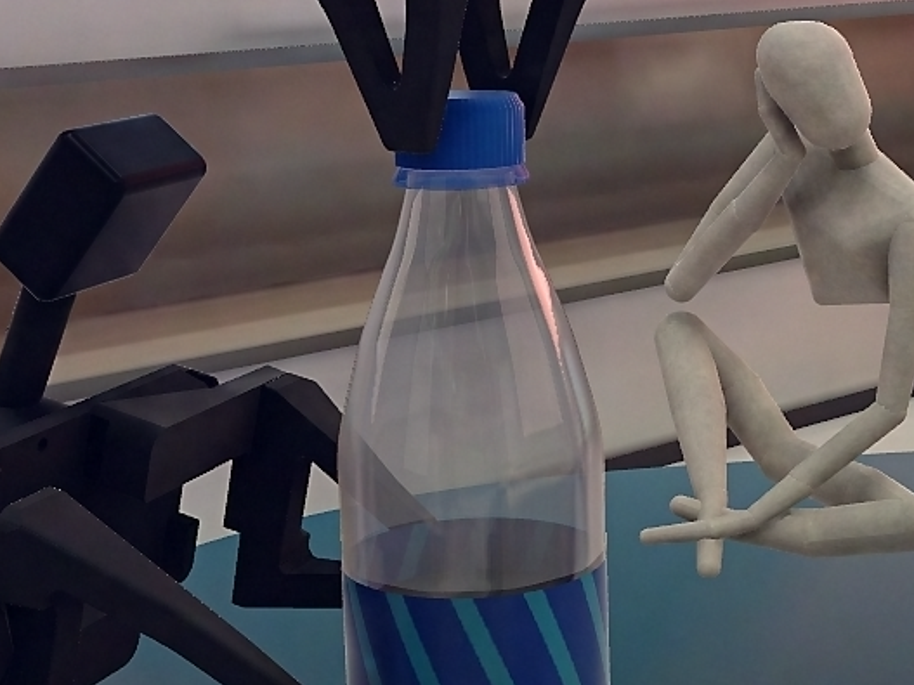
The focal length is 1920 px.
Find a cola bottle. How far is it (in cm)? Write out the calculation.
Position in the image: (436, 394)
Opposite edges: (341, 547), (606, 540)
Apparent size = √((606 - 341)² + (547 - 540)²) = 265 px
Actual size ≈ 6.2 cm
Depth = focal length · actual size / apparent size = 1920 · 6.2 / 265 = 44.9 cm
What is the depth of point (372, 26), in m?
0.434
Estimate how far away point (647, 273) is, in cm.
225.5
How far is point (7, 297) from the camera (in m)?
2.043
